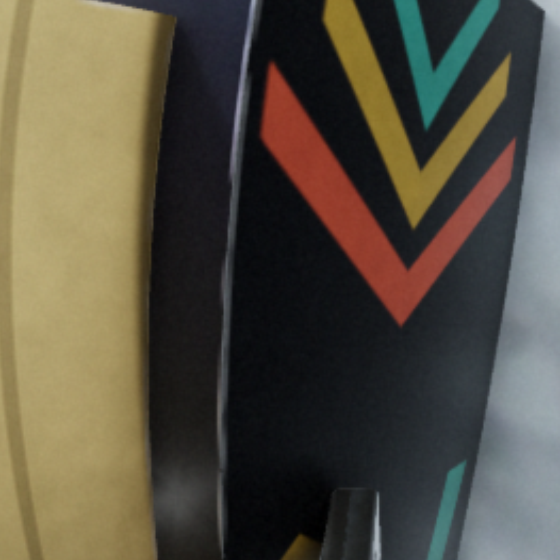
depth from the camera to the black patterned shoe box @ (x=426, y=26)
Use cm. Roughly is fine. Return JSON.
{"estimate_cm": 13}
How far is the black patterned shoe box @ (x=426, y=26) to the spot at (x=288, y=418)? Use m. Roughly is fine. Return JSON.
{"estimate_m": 0.09}
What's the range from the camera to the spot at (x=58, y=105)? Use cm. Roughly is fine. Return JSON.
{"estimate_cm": 10}
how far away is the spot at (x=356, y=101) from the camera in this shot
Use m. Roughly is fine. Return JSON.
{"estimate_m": 0.12}
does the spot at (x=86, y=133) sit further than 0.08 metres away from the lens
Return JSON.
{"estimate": true}
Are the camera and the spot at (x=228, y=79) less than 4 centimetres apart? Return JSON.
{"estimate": false}
